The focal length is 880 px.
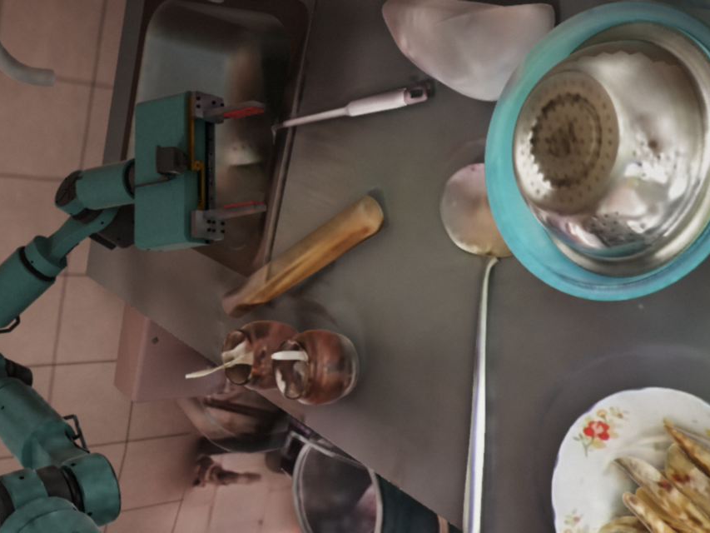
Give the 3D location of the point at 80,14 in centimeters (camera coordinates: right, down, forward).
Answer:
(-42.3, -38.8, 135.5)

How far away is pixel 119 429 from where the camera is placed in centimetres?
161.3

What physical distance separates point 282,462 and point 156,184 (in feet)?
3.635

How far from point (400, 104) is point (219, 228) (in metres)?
0.236

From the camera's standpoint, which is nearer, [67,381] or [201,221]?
[201,221]

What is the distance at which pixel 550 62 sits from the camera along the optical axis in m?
0.712

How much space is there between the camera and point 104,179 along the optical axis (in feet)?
3.070

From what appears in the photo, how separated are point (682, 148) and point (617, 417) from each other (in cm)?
24.0

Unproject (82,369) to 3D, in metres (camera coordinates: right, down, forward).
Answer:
(-0.475, 0.179, 1.535)

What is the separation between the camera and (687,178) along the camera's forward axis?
600mm

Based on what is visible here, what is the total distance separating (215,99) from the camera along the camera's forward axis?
2.896 ft

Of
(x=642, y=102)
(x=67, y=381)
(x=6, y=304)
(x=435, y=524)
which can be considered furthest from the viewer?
(x=435, y=524)

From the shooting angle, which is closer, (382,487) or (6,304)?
(6,304)

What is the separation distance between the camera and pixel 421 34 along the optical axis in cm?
85.2

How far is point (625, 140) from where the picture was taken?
59.7 centimetres

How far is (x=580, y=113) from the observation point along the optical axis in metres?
0.629

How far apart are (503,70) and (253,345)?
423mm
